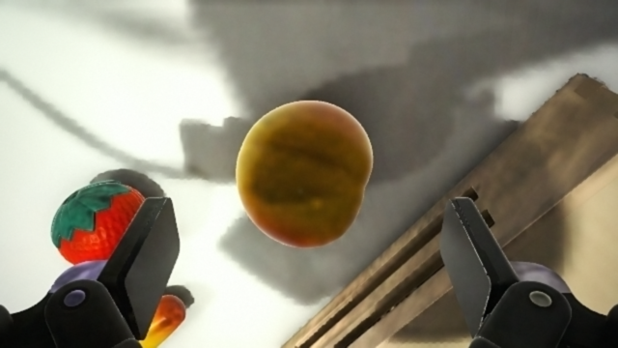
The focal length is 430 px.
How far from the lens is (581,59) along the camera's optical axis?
190 mm

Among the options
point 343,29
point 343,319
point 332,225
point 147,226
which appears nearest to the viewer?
point 147,226

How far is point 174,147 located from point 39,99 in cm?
6.4

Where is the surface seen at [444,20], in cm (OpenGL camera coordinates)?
(5.8, 6.5, -18.1)

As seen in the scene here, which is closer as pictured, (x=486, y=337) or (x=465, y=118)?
(x=486, y=337)

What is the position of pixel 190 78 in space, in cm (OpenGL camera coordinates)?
(-5.3, 4.3, -19.3)

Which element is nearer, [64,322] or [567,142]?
[64,322]

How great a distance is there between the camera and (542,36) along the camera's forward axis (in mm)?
185

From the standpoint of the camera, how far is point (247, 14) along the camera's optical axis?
17.9cm

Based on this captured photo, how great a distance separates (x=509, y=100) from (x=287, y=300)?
0.168 metres

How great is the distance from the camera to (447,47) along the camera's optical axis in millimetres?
187

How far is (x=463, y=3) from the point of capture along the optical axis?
17.8 cm

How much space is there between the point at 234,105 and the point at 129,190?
2.50 inches

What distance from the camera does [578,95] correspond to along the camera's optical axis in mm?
183

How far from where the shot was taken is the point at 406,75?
193mm

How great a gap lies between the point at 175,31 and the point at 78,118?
6.5 centimetres

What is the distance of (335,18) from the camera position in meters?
0.180
